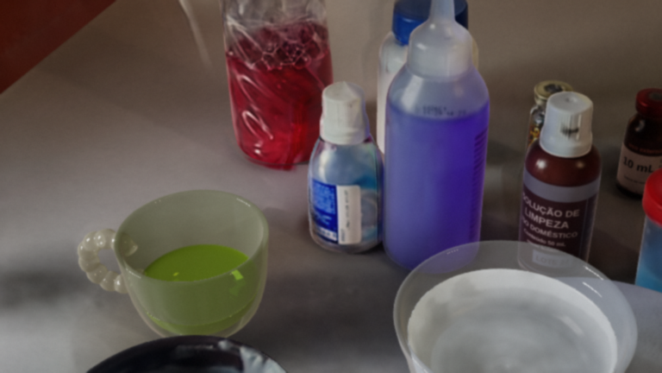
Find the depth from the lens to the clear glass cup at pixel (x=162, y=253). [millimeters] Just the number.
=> 448
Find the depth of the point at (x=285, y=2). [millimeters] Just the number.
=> 495
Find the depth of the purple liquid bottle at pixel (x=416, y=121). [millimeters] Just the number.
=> 420
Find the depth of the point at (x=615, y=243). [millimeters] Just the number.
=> 483
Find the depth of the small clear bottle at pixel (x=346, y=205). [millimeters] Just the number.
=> 464
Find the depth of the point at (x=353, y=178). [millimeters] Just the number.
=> 458
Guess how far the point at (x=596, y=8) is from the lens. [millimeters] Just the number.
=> 708
